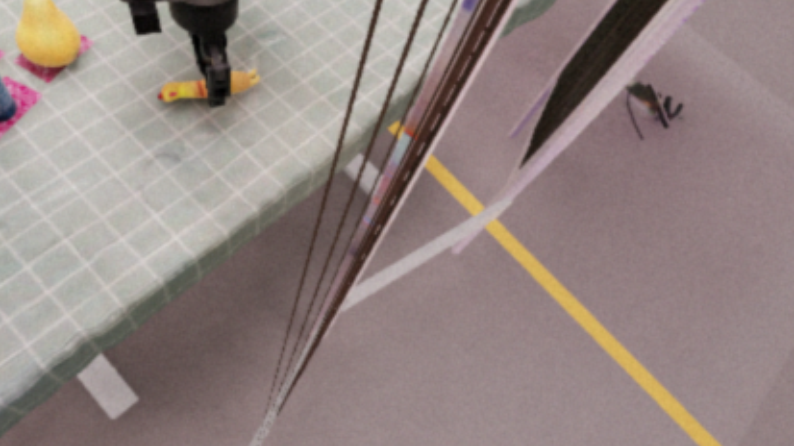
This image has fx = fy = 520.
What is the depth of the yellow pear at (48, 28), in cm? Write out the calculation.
Actual size: about 7.8 cm
Edges: (44, 67), (52, 2)
Apparent size = sqrt((52 - 44)^2 + (67 - 2)^2) = 65 px
Depth = focal length * actual size / apparent size = 520 * 7.8 / 65 = 62.4 cm
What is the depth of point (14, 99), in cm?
66.0
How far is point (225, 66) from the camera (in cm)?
58.3
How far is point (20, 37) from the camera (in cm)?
64.4
